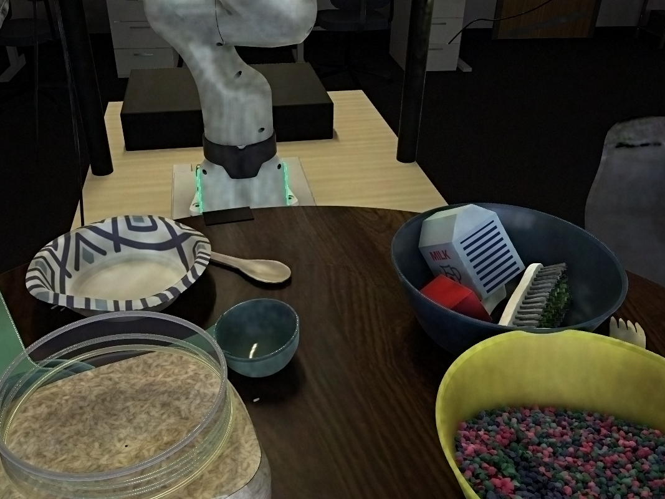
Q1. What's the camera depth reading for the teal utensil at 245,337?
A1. 0.478 m

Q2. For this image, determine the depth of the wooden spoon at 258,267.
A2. 0.570 m

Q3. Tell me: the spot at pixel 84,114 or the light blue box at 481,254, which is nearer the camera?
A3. The light blue box at 481,254

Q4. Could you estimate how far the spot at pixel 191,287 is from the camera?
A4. 0.546 m

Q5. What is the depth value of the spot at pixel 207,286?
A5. 0.548 m

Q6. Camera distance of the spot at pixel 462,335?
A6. 0.433 m

